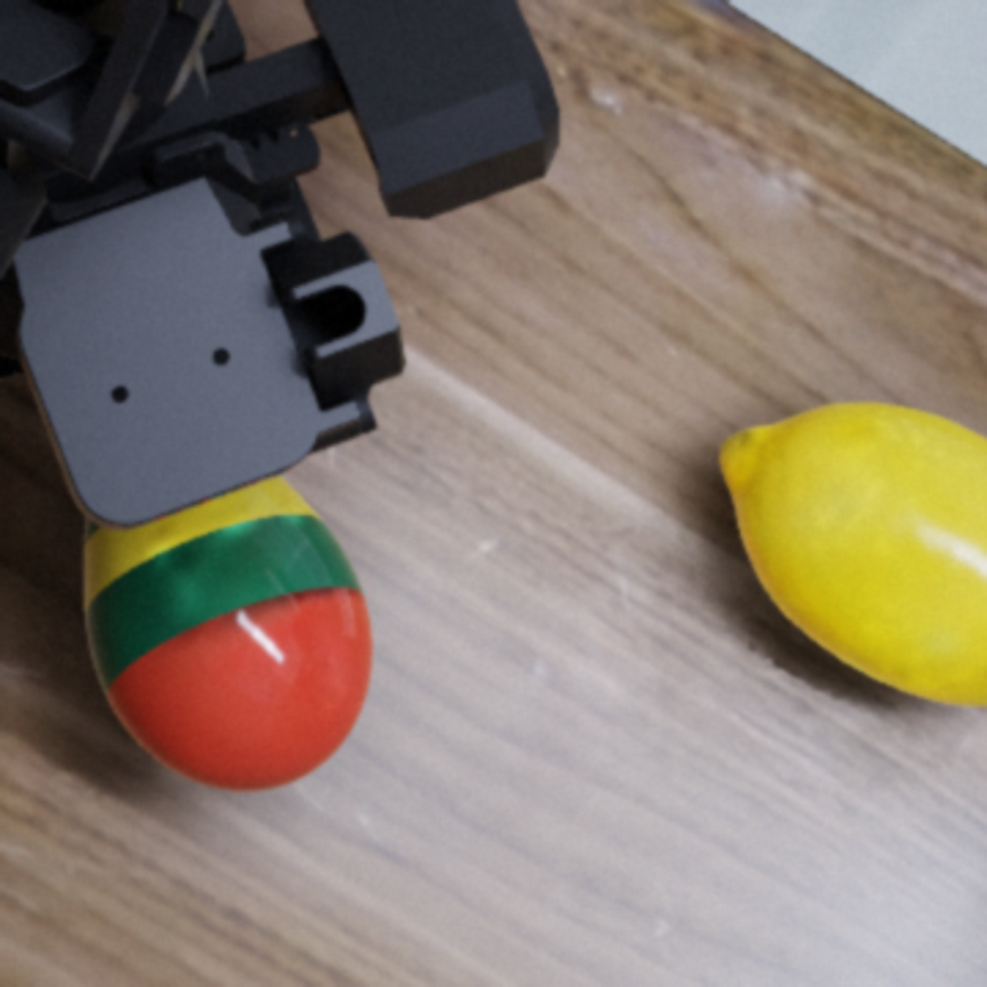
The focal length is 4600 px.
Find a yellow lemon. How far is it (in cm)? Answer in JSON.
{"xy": [881, 585], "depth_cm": 98.0}
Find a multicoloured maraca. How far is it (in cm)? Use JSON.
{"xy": [212, 667], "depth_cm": 93.4}
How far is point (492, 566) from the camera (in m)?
1.021
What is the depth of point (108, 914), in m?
0.993
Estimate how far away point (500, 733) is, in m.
1.014
